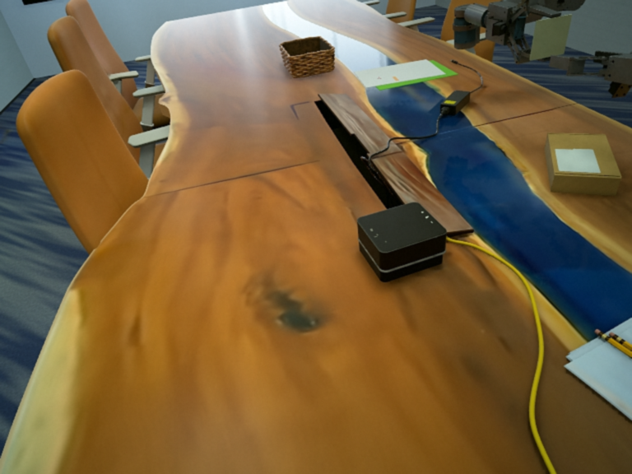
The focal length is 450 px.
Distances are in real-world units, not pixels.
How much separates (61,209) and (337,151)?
0.69 m

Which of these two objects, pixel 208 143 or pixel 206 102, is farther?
pixel 206 102

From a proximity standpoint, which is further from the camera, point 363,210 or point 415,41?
point 415,41

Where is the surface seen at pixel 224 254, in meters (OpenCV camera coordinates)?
(-0.188, 0.036, 0.913)

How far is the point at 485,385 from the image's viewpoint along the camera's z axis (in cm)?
60.6

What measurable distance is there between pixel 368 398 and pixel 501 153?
76.7cm

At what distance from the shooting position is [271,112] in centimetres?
153.2

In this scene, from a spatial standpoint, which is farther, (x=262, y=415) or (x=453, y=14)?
(x=453, y=14)

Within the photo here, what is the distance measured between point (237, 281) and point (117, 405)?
286 millimetres

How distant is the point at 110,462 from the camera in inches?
22.90

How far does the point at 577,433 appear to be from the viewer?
1.773ft

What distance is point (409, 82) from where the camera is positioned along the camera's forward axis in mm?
1596

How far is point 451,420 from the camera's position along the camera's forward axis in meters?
0.57

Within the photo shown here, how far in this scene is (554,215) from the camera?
0.89m

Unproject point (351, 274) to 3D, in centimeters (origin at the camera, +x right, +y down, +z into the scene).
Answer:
(6.6, 6.9, 81.8)

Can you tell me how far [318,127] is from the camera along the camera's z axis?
137.5cm

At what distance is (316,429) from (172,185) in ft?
2.67
